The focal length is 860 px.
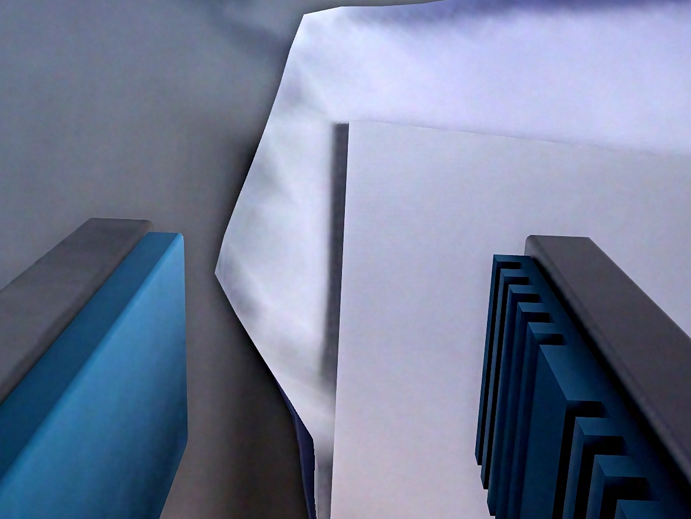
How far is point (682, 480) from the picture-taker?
0.133 feet

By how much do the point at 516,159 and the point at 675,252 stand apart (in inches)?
0.96

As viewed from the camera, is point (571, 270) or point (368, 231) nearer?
point (571, 270)

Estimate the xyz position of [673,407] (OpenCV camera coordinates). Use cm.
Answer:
(1.8, 0.8, 4.6)

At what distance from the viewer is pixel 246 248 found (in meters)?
0.12

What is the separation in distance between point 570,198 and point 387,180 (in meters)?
0.03

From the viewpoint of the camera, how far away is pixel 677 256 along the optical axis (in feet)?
0.37

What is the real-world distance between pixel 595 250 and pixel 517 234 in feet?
0.13

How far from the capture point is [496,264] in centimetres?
7.4

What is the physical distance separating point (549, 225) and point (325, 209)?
0.03 m

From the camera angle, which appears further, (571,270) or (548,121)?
(548,121)

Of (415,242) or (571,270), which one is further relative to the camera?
(415,242)

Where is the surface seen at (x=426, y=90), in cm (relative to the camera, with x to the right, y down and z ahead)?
(1.1, -2.3, 11.7)

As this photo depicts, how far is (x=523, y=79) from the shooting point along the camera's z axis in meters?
0.12

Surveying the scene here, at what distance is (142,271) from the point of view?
66 mm

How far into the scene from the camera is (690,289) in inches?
4.48

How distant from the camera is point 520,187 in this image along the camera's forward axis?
115 millimetres

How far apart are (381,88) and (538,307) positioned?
0.06 m

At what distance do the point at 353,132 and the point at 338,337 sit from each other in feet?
0.09

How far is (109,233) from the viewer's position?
0.07 meters

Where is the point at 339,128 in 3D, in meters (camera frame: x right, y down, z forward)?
(-0.001, -0.018, 0.117)
